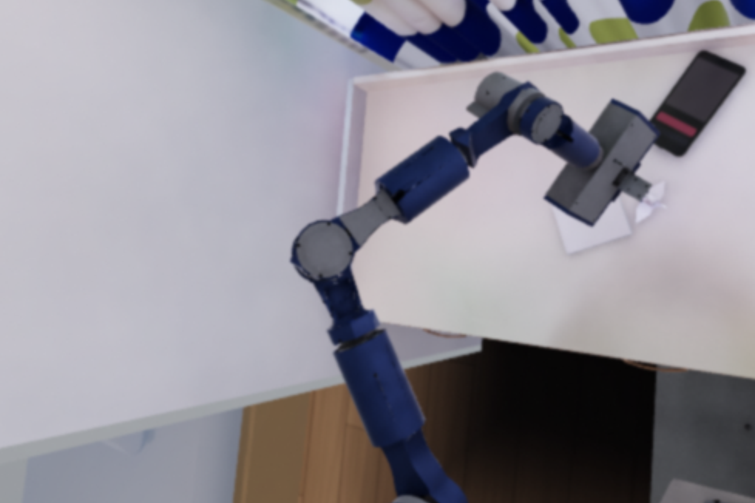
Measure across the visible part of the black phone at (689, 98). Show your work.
Actual size ≈ 7.6 cm
Endpoints: (673, 87), (714, 117)
Size in pixels = √((714 - 673)² + (117 - 87)²) = 51 px
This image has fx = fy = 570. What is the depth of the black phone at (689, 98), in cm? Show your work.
Depth = focal length · actual size / size in pixels = 570 · 7.6 / 51 = 84.9 cm
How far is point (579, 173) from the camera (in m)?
0.74
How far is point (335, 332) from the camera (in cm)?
62.7
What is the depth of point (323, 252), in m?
0.59
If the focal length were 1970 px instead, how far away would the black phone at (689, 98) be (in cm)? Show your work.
Depth = focal length · actual size / size in pixels = 1970 · 7.6 / 51 = 293.6 cm
